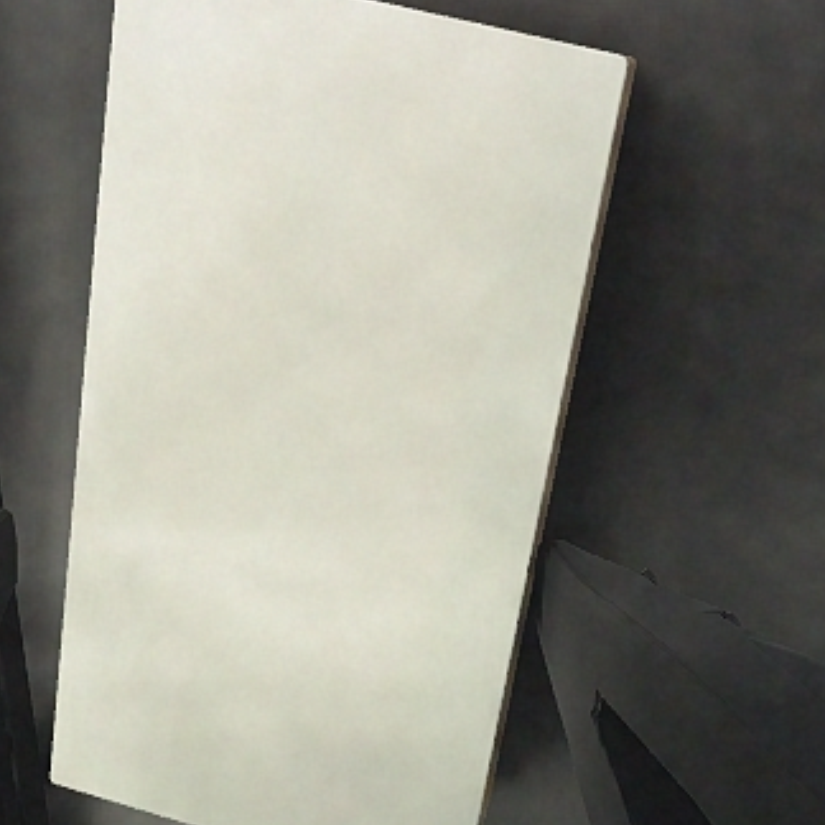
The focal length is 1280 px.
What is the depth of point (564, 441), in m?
0.18
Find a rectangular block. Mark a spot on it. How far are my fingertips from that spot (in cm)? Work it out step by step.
Where the fingertips would meet: pixel (277, 560), depth ≈ 16.3 cm
Rectangular block: pixel (283, 660), depth ≈ 16.7 cm
Forward = object depth − fingertip depth = 16.7 − 16.3 = 0.4 cm
Right of the fingertips ≈ 0.1 cm
Down from the fingertips ≈ 1.4 cm
Total distance = √(forward² + right² + down²) = √(0.4² + 0.1² + 1.4²) = 1.5 cm
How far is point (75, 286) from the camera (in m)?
0.19
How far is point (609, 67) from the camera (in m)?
0.14
